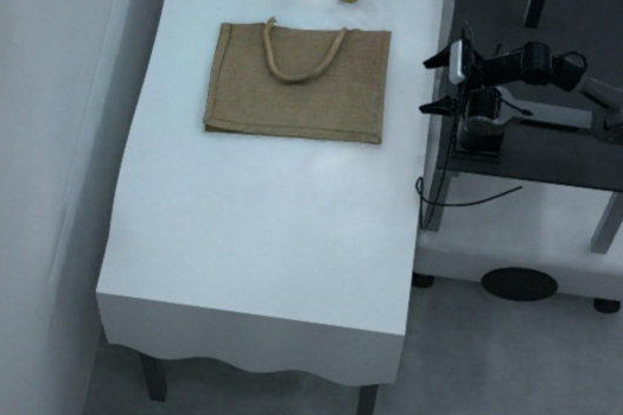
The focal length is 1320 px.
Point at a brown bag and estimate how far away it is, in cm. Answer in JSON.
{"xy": [323, 102], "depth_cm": 293.4}
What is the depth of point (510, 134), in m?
2.812
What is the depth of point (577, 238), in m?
3.333
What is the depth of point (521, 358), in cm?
345.1
